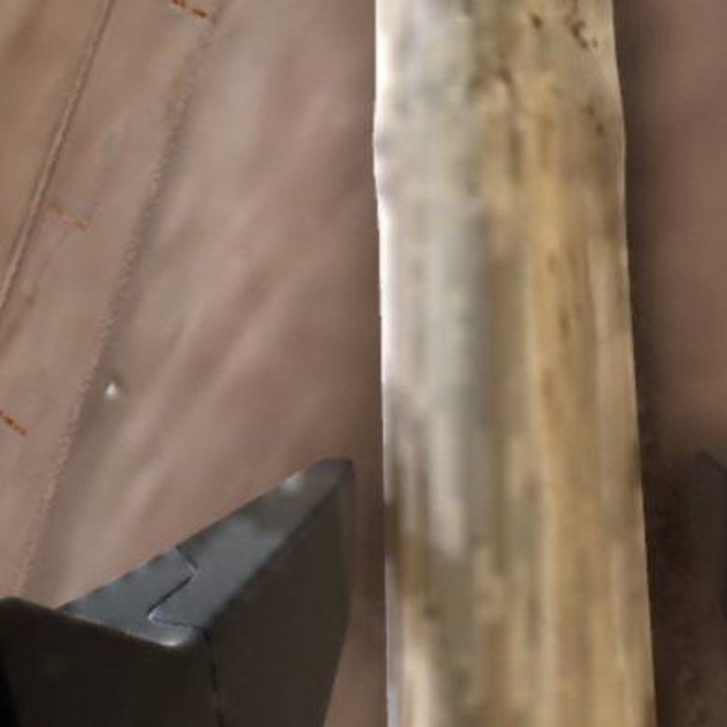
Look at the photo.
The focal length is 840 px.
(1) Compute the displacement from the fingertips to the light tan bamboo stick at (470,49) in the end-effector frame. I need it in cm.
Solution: left: 0.7 cm, then up: 5.6 cm, then forward: 0.9 cm
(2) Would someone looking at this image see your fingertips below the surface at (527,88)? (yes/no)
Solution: yes
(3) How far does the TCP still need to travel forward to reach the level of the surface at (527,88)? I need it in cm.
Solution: 0.5 cm
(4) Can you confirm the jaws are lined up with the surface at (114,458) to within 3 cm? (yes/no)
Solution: no
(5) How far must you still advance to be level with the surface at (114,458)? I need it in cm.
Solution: 3.9 cm
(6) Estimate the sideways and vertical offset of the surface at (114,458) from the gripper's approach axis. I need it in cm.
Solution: left: 7.1 cm, then down: 1.3 cm
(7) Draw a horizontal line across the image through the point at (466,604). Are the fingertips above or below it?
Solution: above
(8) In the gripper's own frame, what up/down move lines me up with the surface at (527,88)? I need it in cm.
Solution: up: 5.1 cm
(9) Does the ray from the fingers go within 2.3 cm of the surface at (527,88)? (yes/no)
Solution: no
